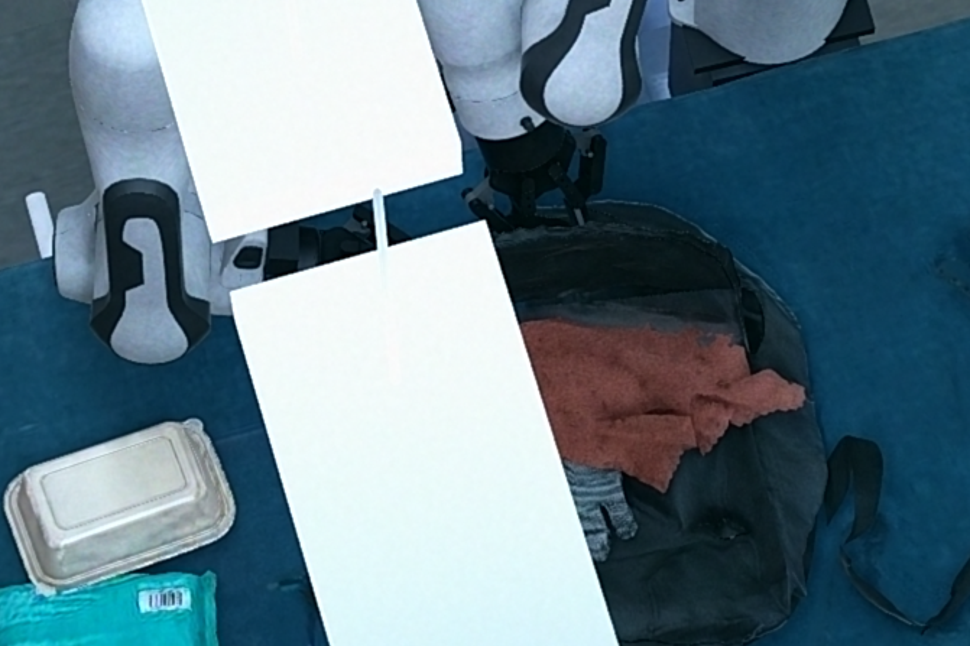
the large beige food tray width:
0.4 feet
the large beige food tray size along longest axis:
0.6 feet
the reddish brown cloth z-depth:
14.0 feet
